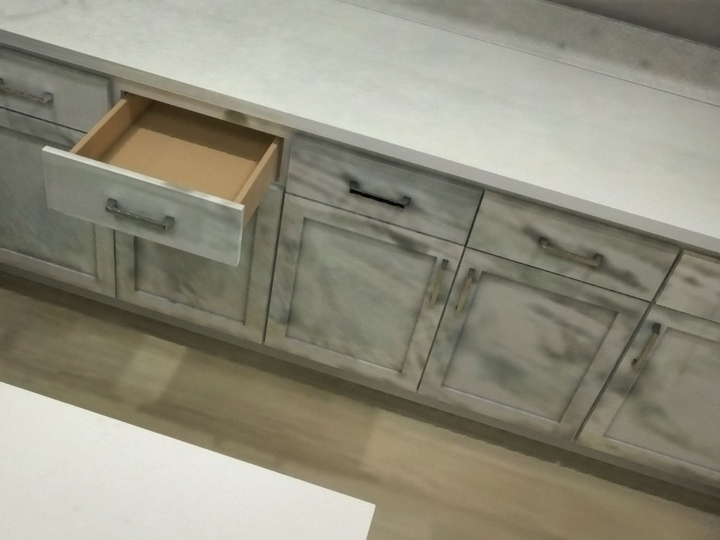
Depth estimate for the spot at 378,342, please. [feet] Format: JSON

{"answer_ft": 7.7}

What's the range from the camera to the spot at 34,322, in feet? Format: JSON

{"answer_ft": 8.4}

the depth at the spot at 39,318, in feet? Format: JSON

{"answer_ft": 8.5}

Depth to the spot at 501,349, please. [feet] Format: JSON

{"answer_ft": 7.4}

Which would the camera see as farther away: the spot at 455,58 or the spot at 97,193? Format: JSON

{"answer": "spot at 455,58"}

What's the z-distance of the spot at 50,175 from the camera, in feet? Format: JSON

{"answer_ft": 6.0}

